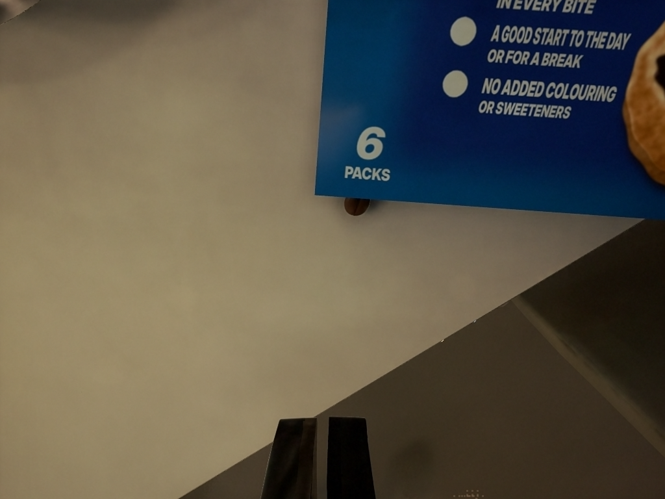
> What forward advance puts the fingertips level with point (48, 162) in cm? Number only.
7.3
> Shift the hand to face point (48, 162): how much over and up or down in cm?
9.4 to the left and 5.6 up
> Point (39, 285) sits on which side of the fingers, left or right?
left
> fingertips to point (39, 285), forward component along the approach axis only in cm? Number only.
7.4
